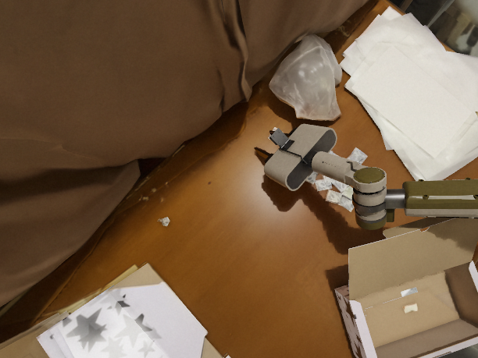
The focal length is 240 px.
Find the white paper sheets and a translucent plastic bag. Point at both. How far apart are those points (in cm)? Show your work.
White paper sheets: pixel (411, 108), depth ≈ 64.2 cm
Translucent plastic bag: pixel (305, 86), depth ≈ 55.6 cm
Difference in the image plane ≈ 29.6 cm
Depth difference = 64.2 - 55.6 = 8.6 cm
Straight-line distance = √(difference in the image plane² + depth difference²) = √(29.6² + 8.6²) = 30.8 cm
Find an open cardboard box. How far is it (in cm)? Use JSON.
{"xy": [410, 257], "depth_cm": 44.3}
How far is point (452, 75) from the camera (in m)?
0.677
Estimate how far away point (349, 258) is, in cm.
40.9
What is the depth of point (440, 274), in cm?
58.3
